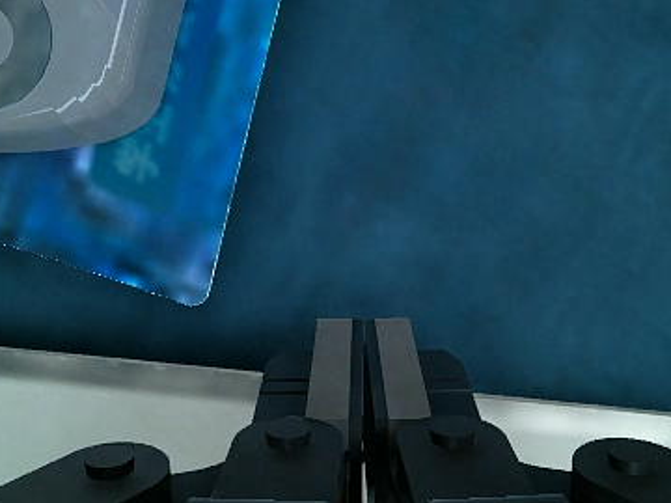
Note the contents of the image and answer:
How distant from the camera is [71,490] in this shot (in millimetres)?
101

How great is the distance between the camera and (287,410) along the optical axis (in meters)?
0.129

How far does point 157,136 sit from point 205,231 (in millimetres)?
19

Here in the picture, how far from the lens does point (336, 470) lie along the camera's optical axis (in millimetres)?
104

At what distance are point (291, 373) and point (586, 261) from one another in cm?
7.0

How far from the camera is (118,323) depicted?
190 millimetres

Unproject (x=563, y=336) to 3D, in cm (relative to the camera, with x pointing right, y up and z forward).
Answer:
(4.2, -1.6, 18.7)

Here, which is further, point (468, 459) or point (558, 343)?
point (558, 343)

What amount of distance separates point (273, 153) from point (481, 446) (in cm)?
9.0

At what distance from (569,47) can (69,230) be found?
0.311 ft

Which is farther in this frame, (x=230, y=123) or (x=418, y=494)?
(x=230, y=123)

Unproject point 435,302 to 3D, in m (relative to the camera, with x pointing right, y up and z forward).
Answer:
(0.018, -0.009, 0.188)

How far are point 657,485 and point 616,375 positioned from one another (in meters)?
0.089

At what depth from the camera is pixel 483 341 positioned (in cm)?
18.8

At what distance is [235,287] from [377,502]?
0.075 m

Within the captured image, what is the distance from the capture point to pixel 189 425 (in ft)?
0.601

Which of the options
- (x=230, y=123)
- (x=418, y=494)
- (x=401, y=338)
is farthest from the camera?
(x=230, y=123)

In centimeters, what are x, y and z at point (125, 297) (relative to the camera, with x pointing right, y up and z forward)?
(-3.8, -0.8, 19.0)

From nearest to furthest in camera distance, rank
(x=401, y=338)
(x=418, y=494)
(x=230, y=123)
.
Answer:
(x=418, y=494)
(x=401, y=338)
(x=230, y=123)

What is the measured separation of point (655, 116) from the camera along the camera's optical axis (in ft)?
0.600

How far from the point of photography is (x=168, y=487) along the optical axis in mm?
105

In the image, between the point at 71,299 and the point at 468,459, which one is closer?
the point at 468,459

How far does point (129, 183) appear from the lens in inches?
7.15
